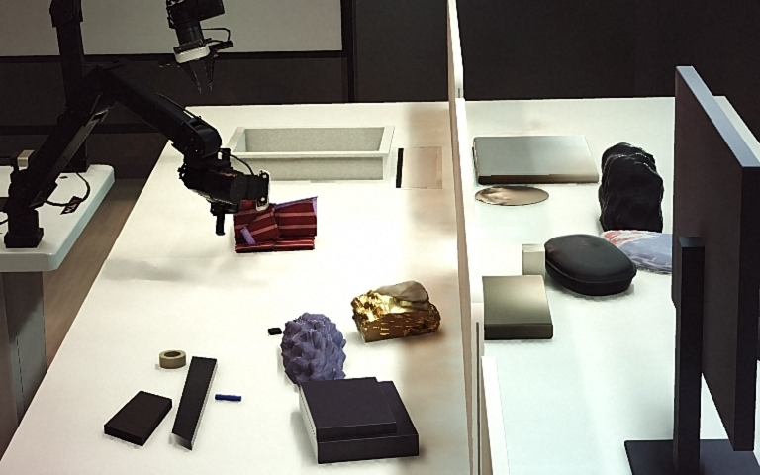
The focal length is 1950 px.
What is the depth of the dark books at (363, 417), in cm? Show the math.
Actual size: about 15.4 cm
Edges: (305, 423), (408, 414)
Size in pixels = sqrt((408 - 305)^2 + (423 - 414)^2) = 103 px
Distance = focal length * actual size / size in pixels = 1950 * 15.4 / 103 = 291.6 cm
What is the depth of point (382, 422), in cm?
280.3
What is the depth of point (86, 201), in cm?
423.0
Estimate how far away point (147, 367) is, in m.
3.200
